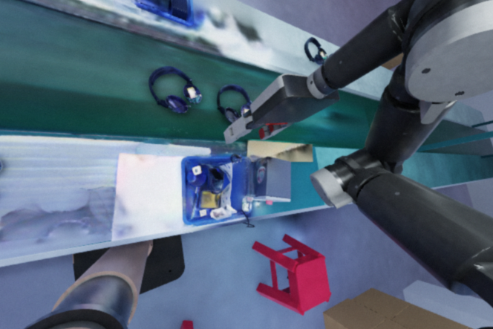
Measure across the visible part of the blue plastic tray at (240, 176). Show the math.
Actual size ≈ 26.8 cm
Edge pixels: (181, 190), (251, 190)
Apparent size = 251 - 181 = 70 px
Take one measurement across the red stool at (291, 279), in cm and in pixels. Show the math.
Actual size ≈ 59.1 cm
Edge pixels: (284, 235), (297, 312)
Apparent size = √((297 - 284)² + (312 - 235)²) = 78 px
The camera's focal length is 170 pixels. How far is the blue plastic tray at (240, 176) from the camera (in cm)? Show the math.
Distance = focal length × actual size / apparent size = 170 × 26.8 / 70 = 65.1 cm
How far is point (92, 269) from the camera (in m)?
0.410
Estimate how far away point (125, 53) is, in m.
0.597
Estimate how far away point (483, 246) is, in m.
0.143
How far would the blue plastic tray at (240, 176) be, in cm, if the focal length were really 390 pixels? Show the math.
Distance = focal length × actual size / apparent size = 390 × 26.8 / 70 = 149.3 cm
